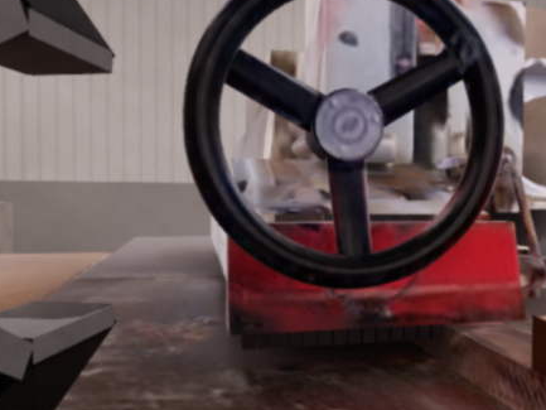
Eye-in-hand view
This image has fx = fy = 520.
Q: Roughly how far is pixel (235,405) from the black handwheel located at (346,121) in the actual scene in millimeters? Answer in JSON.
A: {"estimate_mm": 208}
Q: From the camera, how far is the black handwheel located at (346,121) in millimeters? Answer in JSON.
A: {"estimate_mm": 360}
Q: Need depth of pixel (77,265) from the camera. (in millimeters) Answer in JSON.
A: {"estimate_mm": 1110}
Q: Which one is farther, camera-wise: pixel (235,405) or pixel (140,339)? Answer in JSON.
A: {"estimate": "pixel (140,339)"}
